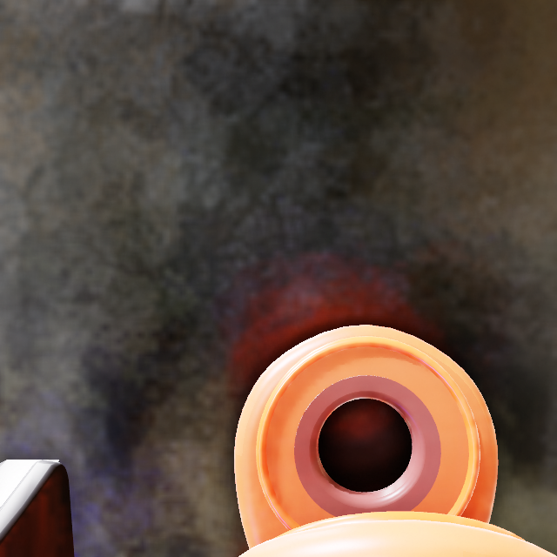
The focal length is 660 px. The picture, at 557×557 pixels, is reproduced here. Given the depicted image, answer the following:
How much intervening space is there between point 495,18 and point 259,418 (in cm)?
5.7

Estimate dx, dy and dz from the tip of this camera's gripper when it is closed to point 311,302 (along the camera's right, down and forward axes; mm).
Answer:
(-2, -26, 4)

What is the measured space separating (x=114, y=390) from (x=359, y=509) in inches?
1.44

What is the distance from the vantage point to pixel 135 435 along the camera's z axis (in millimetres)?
92

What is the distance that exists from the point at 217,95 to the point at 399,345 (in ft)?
0.128

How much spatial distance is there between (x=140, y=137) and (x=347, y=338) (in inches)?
1.46

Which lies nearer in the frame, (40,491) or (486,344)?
(40,491)

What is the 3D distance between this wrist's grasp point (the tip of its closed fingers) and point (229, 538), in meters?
0.019

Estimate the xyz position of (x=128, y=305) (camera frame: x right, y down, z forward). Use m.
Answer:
(-0.020, 0.004, 0.089)

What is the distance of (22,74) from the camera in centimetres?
8.3

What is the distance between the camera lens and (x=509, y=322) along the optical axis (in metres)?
0.088

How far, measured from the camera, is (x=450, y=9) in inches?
3.18

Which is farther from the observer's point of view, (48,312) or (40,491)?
(48,312)

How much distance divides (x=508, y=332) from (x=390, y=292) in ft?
0.055

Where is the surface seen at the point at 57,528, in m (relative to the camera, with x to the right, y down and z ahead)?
(-0.025, 0.028, 0.073)

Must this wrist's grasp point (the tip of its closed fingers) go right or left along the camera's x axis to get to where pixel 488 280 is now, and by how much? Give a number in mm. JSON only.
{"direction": "right", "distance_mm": 21}

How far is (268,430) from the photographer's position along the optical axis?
0.081 metres

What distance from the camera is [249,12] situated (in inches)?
3.20

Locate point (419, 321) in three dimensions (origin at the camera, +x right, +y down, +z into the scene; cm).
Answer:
(1.9, 0.6, 8.8)

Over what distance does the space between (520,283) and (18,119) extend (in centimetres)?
6.9

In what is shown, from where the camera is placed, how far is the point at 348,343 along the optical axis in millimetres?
82

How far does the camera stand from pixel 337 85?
0.271ft

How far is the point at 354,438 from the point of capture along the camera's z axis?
0.092 meters
